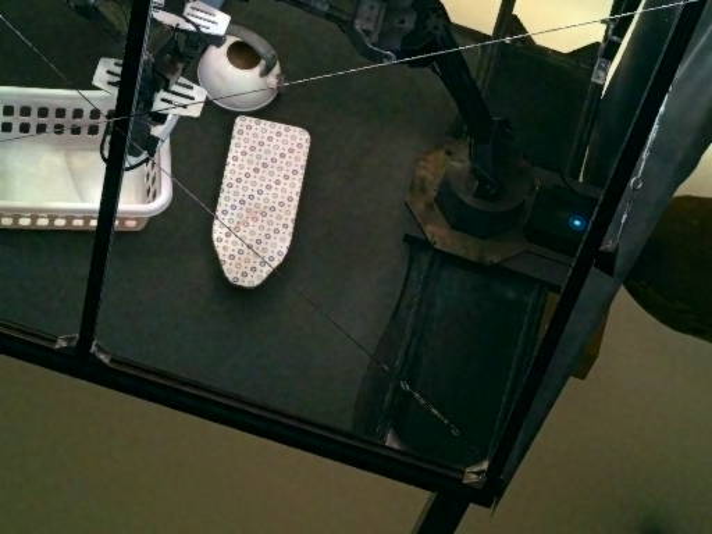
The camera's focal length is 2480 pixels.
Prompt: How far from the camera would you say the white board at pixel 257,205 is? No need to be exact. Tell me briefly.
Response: Around 3.6 m.

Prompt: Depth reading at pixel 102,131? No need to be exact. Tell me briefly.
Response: 3.6 m or so.

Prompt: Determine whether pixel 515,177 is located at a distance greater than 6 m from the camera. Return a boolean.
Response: False

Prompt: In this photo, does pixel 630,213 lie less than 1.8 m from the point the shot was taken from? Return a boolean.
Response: False

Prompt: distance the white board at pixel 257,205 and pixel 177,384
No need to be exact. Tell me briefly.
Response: Close to 0.3 m.

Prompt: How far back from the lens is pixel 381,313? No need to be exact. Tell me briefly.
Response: About 3.6 m.

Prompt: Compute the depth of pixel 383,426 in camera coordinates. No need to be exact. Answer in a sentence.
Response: The depth is 3.5 m.

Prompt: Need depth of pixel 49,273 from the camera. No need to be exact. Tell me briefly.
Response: About 3.5 m from the camera.

